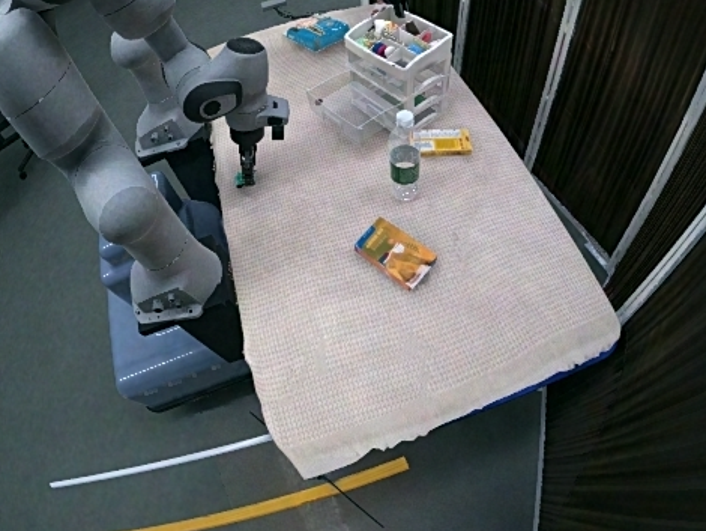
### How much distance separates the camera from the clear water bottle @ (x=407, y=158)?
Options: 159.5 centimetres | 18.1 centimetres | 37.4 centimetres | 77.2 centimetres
77.2 centimetres

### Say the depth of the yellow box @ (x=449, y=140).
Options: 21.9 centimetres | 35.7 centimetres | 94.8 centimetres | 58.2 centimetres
94.8 centimetres

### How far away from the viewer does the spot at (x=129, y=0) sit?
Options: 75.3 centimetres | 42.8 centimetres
42.8 centimetres

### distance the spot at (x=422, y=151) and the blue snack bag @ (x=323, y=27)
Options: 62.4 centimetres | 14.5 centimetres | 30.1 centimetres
62.4 centimetres

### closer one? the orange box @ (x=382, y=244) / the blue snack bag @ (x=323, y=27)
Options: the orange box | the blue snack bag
the orange box

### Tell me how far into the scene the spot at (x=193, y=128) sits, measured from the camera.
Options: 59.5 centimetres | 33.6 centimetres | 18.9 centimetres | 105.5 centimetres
105.5 centimetres

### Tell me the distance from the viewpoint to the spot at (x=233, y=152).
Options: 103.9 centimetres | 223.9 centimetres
103.9 centimetres

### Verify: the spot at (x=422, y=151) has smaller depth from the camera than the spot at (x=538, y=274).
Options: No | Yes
No

